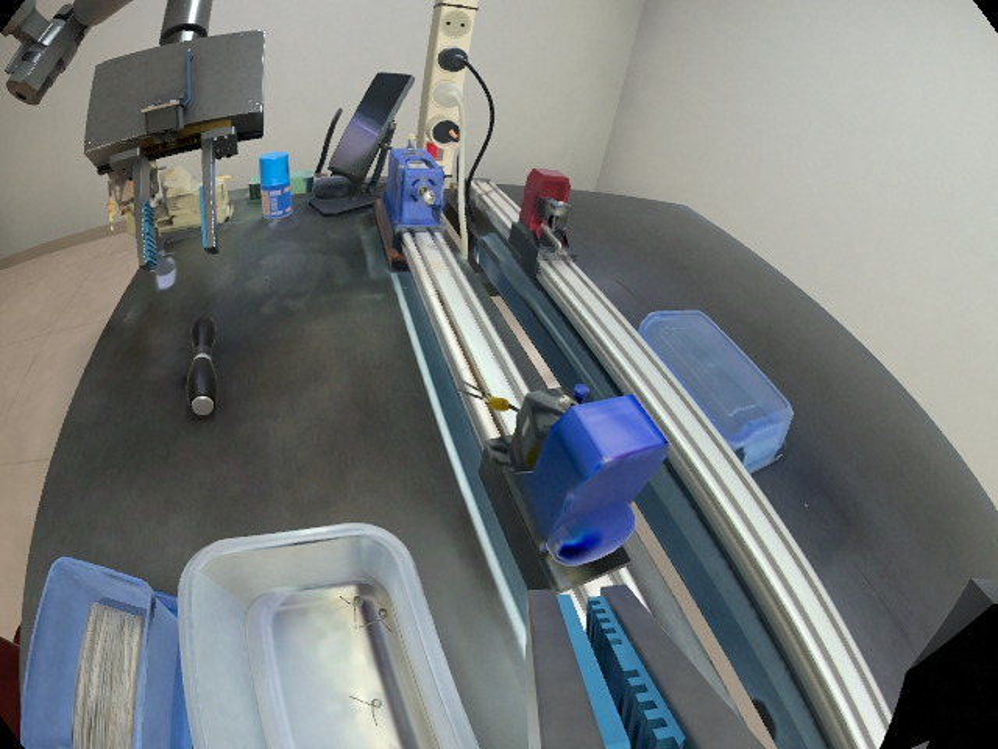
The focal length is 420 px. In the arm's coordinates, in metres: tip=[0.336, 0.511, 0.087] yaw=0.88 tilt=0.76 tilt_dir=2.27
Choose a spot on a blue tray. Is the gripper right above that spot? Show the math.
Blue tray: pixel (156, 682)
Spot straight below the gripper: (492, 683)
Error right in the picture ≈ -0.148 m
Error up in the picture ≈ -0.034 m
Picture right, in the arm's axes = (cos(yaw), sin(yaw)) = (cos(0.88), sin(0.88)) = (0.637, 0.771)
Picture up, in the arm's axes = (-sin(yaw), cos(yaw)) = (-0.771, 0.637)
Move = error right * picture right + error up * picture up = -0.148 * (0.637, 0.771) + (-0.034) * (-0.771, 0.637) = (-0.068, -0.136) m
New position = tip + move = (0.336, 0.511) + (-0.068, -0.136) = (0.268, 0.375) m
Length of the move = sqrt((-0.068)^2 + (-0.136)^2) = 0.152 m
Lined up (within 0.02 m)? 0.152 >= 0.02, so no
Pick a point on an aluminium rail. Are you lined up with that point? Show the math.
Aluminium rail: pixel (573, 506)
Spot straight below the gripper: (492, 683)
Error right in the picture ≈ 0.015 m
Error up in the picture ≈ 0.053 m
Picture right, in the arm's axes = (cos(yaw), sin(yaw)) = (cos(0.88), sin(0.88)) = (0.637, 0.771)
Picture up, in the arm's axes = (-sin(yaw), cos(yaw)) = (-0.771, 0.637)
Move = error right * picture right + error up * picture up = 0.015 * (0.637, 0.771) + 0.053 * (-0.771, 0.637) = (-0.031, 0.045) m
New position = tip + move = (0.336, 0.511) + (-0.031, 0.045) = (0.305, 0.556) m
Length of the move = sqrt((-0.031)^2 + 0.045^2) = 0.055 m
Lined up (within 0.02 m)? 0.055 >= 0.02, so no
